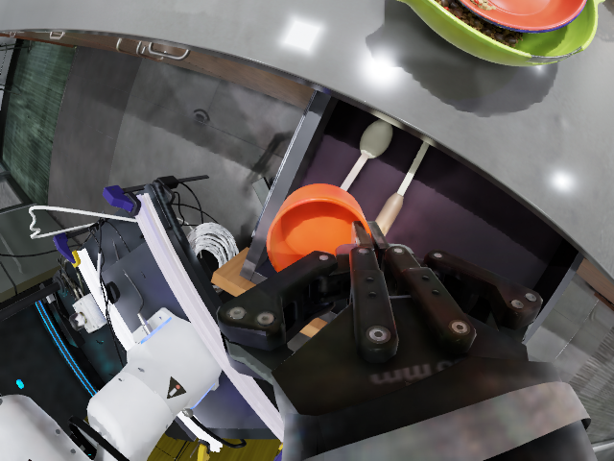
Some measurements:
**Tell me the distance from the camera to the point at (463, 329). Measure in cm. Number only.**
6.9

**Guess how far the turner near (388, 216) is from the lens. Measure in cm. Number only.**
35.6

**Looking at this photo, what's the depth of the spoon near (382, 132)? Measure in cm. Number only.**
34.4

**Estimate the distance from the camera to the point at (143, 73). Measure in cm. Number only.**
122.9

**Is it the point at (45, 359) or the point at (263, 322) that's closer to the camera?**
point at (263, 322)

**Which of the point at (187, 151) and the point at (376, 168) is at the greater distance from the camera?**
point at (187, 151)

